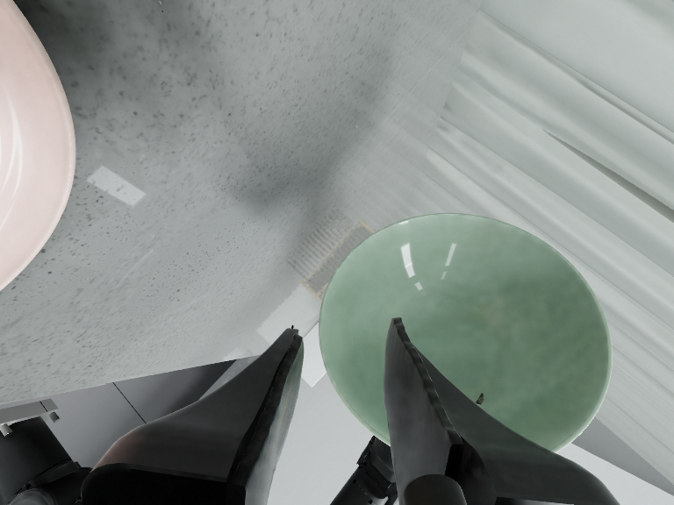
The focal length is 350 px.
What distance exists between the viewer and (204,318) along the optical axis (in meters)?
0.447

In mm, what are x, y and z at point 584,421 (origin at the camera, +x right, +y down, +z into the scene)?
(136, 93, 191)

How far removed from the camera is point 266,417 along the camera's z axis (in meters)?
0.069

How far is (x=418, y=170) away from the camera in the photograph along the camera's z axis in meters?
0.830

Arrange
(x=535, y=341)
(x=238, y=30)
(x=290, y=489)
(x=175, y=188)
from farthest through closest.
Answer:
(x=290, y=489) → (x=535, y=341) → (x=175, y=188) → (x=238, y=30)

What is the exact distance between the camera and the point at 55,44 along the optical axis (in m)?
0.135

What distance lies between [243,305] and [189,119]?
1.188 feet

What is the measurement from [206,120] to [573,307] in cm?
28.2

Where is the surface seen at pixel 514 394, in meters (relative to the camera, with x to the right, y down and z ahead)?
(0.139, 0.112, 0.273)

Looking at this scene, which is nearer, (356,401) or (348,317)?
(356,401)

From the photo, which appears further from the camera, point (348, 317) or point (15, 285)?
point (348, 317)

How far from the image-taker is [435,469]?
64 millimetres

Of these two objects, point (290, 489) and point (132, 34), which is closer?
point (132, 34)

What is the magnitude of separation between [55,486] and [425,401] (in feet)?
1.922

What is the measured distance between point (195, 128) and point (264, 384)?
18.9 centimetres

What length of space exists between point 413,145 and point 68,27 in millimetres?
576

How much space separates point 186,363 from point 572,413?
1.564 ft

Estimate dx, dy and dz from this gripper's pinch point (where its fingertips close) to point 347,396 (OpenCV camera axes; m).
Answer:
(0.004, 0.062, 0.115)

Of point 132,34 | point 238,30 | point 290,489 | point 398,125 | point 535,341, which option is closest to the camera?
point 132,34

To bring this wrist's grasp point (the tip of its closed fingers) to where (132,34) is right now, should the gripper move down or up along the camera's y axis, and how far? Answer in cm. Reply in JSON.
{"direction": "up", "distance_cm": 13.1}

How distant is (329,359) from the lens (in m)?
0.248

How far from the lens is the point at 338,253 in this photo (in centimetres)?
79.1

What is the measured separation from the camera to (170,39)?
0.167 m

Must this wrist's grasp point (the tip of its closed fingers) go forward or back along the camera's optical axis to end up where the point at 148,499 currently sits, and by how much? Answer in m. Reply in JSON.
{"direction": "back", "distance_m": 0.072}

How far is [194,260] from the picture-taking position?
12.86 inches

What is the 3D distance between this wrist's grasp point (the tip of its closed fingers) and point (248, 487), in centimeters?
7.2

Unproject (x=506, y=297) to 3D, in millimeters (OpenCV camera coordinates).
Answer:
(150, 40, 308)
